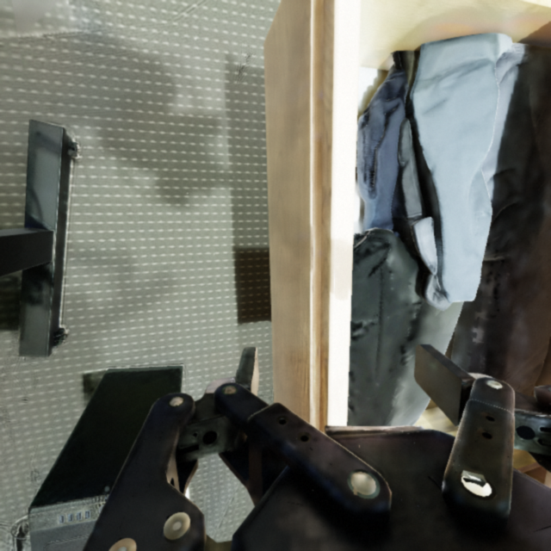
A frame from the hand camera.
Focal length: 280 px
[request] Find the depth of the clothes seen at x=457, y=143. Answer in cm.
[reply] 32.1 cm
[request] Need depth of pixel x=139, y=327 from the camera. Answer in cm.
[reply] 90.8 cm
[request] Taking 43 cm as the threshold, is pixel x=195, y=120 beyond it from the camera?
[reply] yes
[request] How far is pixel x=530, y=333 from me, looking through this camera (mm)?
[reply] 457 mm
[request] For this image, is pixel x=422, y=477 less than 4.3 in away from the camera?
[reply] yes
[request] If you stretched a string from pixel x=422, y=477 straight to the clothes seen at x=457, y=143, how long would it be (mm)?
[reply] 363 mm
